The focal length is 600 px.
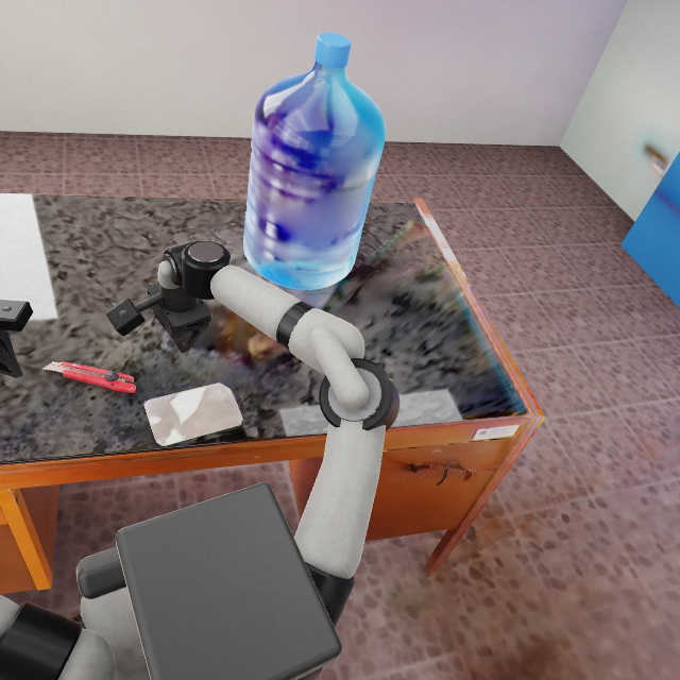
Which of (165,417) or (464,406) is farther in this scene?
(464,406)

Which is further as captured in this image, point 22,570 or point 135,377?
point 22,570

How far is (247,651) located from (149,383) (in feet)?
2.560

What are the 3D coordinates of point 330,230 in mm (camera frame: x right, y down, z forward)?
(-18, -220, 1195)

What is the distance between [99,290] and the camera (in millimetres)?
1209

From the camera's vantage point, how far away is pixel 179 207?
57.19 inches

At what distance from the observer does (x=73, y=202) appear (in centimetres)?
139.4

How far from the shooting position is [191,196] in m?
2.786

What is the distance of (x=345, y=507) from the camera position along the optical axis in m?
0.656

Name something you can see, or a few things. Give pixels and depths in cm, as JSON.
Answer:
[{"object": "brown desk drawer", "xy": [470, 458], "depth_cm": 125.2}, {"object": "flat rectangular card", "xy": [189, 421], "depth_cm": 102.8}, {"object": "big blue water bottle", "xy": [304, 159], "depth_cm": 107.7}, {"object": "red utility knife", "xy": [70, 369], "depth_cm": 105.1}]

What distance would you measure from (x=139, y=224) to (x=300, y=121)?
20.54 inches

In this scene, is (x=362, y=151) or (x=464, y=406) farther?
(x=464, y=406)

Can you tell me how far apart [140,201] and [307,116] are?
576mm

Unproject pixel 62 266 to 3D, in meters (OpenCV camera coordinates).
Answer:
(-0.576, -0.153, 1.239)

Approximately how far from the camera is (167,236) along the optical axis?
1.368 m

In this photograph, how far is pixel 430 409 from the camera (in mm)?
1147

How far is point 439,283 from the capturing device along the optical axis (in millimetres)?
1430

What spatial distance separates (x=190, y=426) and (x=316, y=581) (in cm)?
46.3
